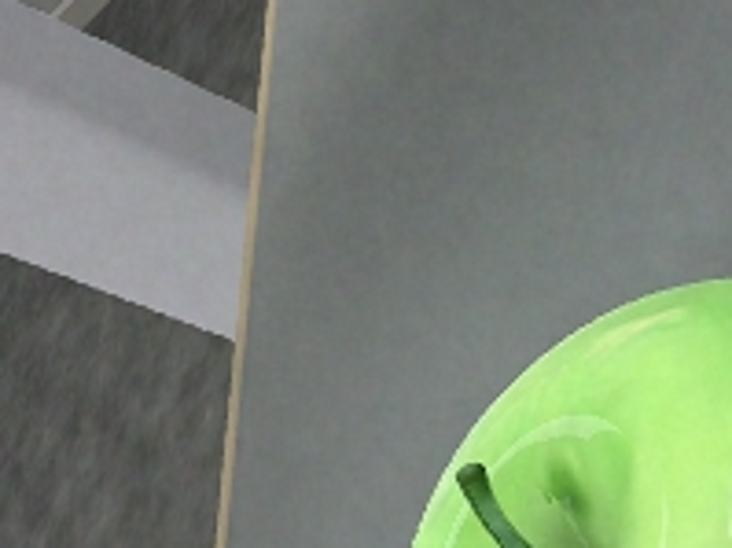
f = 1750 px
### Report the depth value at the surface at 413,307.
34.7 cm

### How far away does the surface at 590,159 sit from the point where this was shot?
31.4 cm

### What's the depth of the surface at 693,329 in this frame?
17.4 cm

